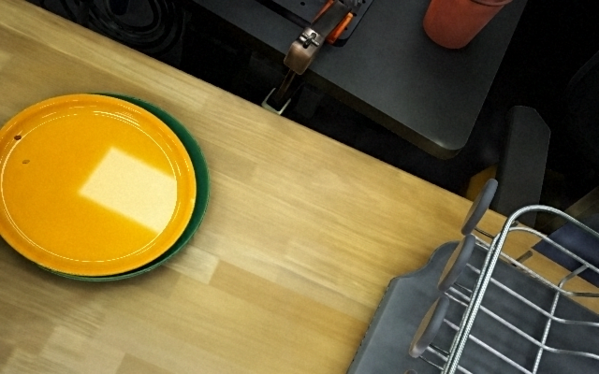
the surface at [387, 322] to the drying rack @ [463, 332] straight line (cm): 11
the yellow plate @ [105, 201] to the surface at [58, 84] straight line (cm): 14
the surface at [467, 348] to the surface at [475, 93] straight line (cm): 28
